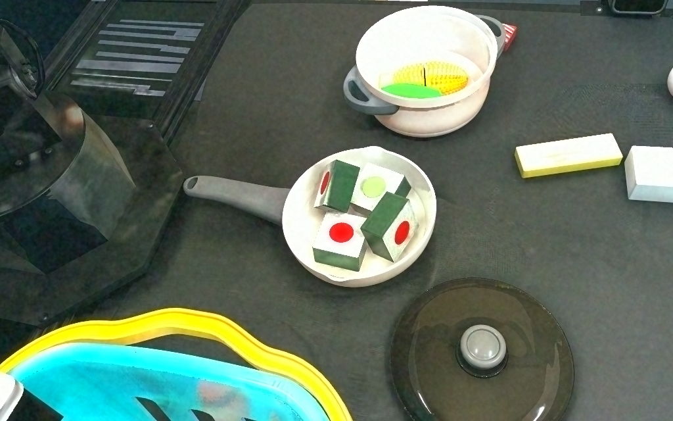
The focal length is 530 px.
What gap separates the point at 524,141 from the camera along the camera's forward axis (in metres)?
0.446

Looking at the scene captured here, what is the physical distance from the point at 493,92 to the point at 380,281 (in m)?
0.221

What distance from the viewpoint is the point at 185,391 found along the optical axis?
26.0cm

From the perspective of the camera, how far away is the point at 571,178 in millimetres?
419

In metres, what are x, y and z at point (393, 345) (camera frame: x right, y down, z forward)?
(0.038, 0.090, 0.356)

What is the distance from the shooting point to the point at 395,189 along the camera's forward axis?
0.400 metres

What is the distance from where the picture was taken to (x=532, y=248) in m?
0.391

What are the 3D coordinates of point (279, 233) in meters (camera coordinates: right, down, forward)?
(-0.046, 0.019, 0.432)

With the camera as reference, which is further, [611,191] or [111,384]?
[611,191]

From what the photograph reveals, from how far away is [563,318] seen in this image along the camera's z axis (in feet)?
1.180

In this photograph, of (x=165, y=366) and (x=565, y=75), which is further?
(x=565, y=75)

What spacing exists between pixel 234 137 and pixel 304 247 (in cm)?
14.9

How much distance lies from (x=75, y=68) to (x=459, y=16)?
42.3 centimetres

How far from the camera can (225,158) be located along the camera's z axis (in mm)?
487

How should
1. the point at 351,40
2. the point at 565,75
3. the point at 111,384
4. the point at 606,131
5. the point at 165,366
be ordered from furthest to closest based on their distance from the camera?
1. the point at 351,40
2. the point at 565,75
3. the point at 606,131
4. the point at 111,384
5. the point at 165,366

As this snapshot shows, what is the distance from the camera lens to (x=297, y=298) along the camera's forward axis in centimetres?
39.8

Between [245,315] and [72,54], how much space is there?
400 mm

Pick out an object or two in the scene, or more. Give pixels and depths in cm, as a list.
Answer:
- sushi block (349, 252): 38.2 cm
- pot (423, 26): 48.4 cm
- toy sushi slice (388, 229): 36.9 cm
- yellow block (560, 158): 41.8 cm
